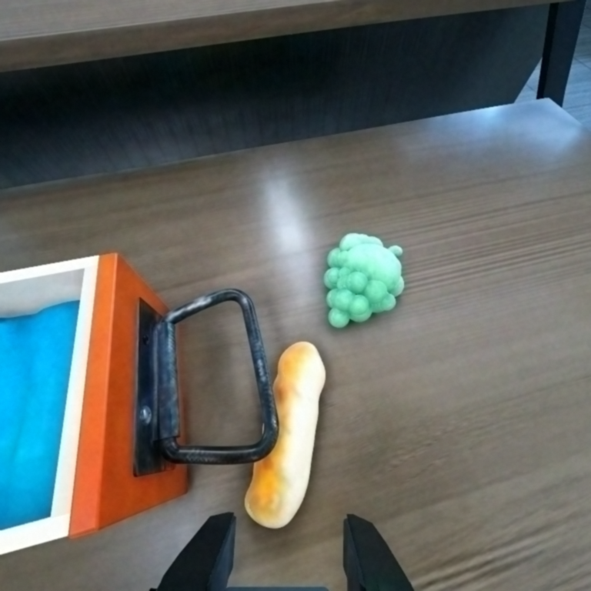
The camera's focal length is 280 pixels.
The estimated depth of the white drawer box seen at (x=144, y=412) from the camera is 13.1cm.
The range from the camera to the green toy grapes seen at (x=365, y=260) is 19.9cm.
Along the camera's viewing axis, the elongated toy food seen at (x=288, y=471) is 14.9cm out.
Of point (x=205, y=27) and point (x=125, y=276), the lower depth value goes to point (x=125, y=276).
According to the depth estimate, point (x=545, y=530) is 15.7cm from the camera.
